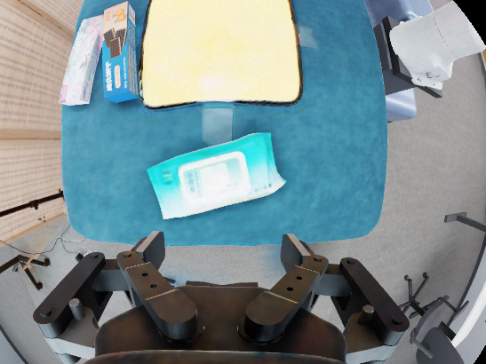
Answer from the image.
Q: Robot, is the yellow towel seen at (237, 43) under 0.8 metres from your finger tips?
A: yes
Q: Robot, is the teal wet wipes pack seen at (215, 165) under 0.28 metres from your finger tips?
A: yes
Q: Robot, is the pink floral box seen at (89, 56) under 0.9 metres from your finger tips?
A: yes
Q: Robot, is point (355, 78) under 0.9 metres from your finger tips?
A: yes
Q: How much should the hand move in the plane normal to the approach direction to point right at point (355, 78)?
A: 0.269 metres to the right, then 0.236 metres up
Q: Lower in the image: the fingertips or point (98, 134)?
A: the fingertips
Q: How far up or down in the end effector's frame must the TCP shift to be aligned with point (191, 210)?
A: 0.023 metres down
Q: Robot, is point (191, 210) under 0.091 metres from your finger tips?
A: no
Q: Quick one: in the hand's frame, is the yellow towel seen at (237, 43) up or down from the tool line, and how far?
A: 0.273 metres up
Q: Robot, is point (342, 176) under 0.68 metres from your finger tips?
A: yes
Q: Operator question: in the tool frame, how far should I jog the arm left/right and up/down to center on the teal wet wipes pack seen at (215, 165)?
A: 0.013 metres to the left, then 0.048 metres up
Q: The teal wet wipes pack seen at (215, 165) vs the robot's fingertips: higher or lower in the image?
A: higher
